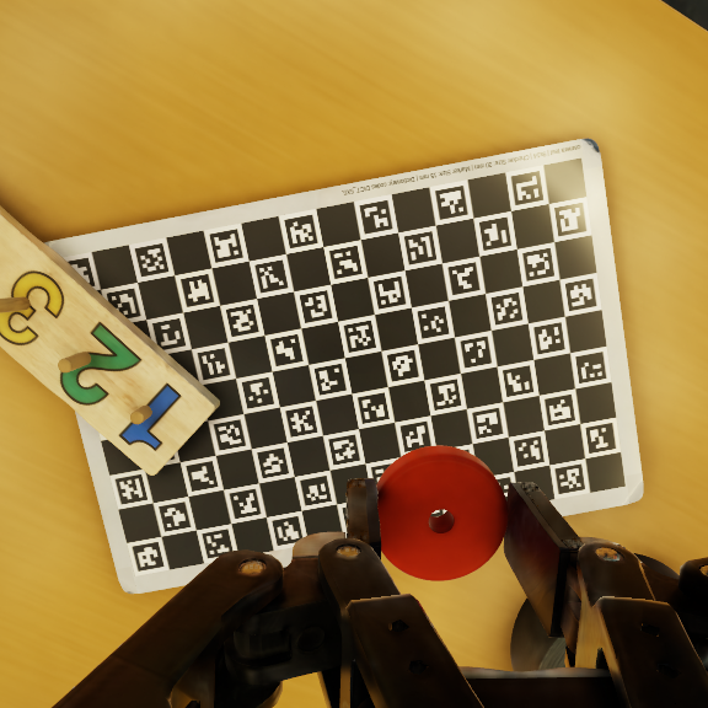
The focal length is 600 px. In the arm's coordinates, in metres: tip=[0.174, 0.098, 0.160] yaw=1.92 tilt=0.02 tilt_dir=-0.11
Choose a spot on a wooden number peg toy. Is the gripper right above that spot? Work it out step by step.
Wooden number peg toy: pixel (4, 282)
Spot straight below the gripper: (392, 372)
Offset right in the picture ≈ -0.199 m
Offset up in the picture ≈ 0.043 m
Picture right, in the arm's axes = (cos(yaw), sin(yaw)) = (cos(1.92), sin(1.92)) = (-0.342, 0.940)
Picture up, in the arm's axes = (-sin(yaw), cos(yaw)) = (-0.940, -0.342)
Move = offset right × picture right + offset up × picture up = -0.199 × (-0.342, 0.940) + 0.043 × (-0.940, -0.342) = (0.028, -0.202) m
New position = tip + move = (0.174, 0.098) + (0.028, -0.202) = (0.202, -0.104) m
Length of the move = √(0.028² + (-0.202)²) = 0.204 m
Lined up (within 0.02 m)? 0.204 ≥ 0.02, so no
